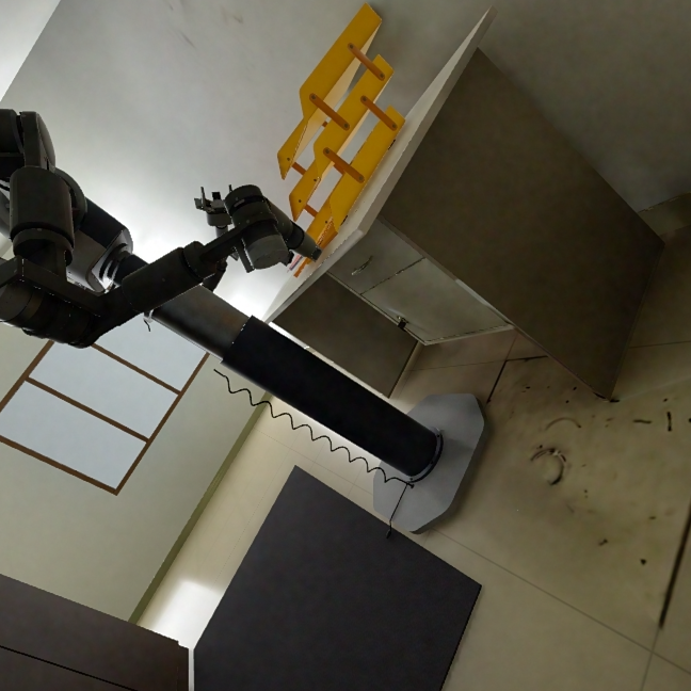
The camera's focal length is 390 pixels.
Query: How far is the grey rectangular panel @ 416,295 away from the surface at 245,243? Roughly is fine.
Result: ~51 cm.
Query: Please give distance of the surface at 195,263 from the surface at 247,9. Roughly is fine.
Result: ~101 cm.
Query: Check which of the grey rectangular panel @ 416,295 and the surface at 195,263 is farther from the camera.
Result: The grey rectangular panel @ 416,295.
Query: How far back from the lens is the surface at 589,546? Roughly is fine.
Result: ~76 cm.
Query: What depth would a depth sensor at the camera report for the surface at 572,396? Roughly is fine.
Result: ~102 cm.
